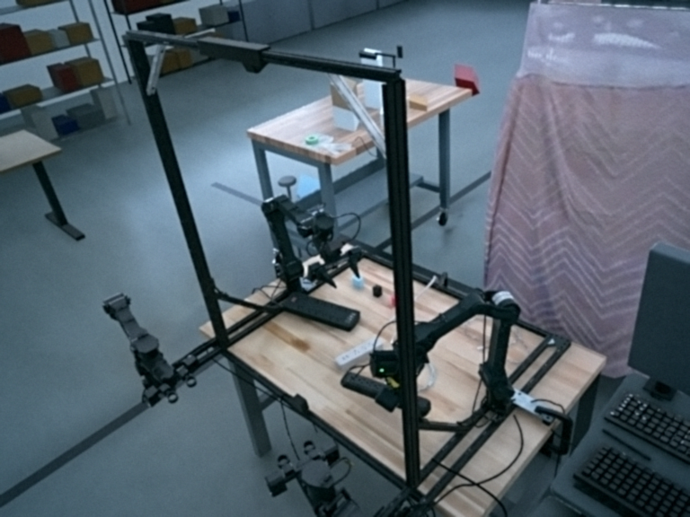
**Question:** Roughly how much farther back than the keyboard at (652, 493) is the large black power strip at (350, 319)? [cm] Digits only.
**Answer:** 87

**Question:** Compute the norm of the vector from the white power strip at (340, 363) to pixel (350, 289). [cm] Digits only.
**Answer:** 45

**Question:** Please report the distance between the lens and pixel (613, 108). [cm] Digits only.
**Answer:** 203

**Question:** I'm trying to figure out if pixel (350, 289) or the white power strip at (340, 363) is closer to the camera. Which?
**Answer:** white power strip at (340, 363)

**Question:** I'd like the distance from the camera to pixel (111, 486). [cm] Digits only.
**Answer:** 251

**Question:** the depth at pixel (585, 400)? [cm] Digits only.
**Answer:** 218

